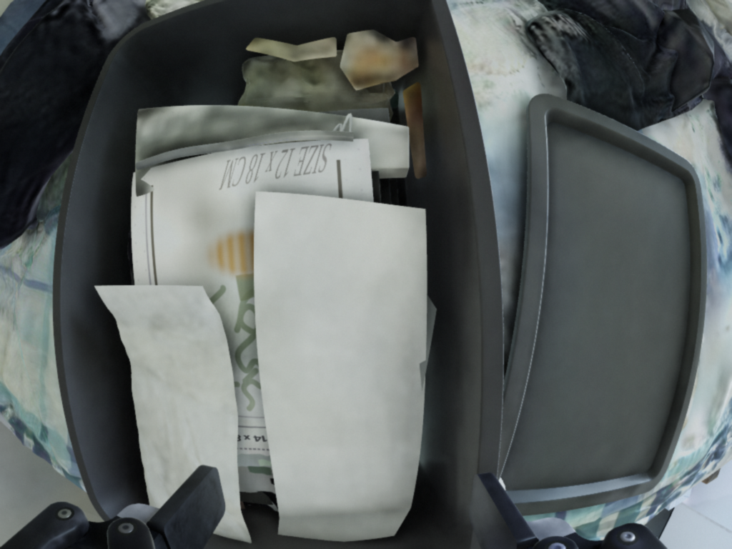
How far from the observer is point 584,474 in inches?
8.08

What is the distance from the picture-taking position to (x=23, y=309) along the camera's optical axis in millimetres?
216

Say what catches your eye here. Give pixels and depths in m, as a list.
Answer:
- dark grey box lid [649, 263]: 0.216 m
- white paper [204, 407]: 0.146 m
- white card [315, 274]: 0.143 m

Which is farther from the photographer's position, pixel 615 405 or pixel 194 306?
pixel 615 405

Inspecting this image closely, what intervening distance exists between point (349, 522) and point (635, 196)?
0.358m

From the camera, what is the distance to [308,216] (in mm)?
140

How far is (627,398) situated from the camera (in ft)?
0.683

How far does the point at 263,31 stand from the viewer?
0.580 ft

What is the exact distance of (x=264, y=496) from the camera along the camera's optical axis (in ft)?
0.522

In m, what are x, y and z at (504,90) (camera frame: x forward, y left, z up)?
(0.230, -0.123, 0.164)

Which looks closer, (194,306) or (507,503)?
(507,503)

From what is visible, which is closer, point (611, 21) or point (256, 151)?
point (256, 151)

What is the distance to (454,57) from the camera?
13.4cm

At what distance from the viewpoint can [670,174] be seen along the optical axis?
0.222 meters

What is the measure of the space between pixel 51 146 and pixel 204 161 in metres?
0.207

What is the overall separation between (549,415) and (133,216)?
0.331 metres

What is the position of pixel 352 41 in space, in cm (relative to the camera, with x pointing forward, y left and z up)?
(16.6, 0.9, 15.0)

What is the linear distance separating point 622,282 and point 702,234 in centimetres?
14.9
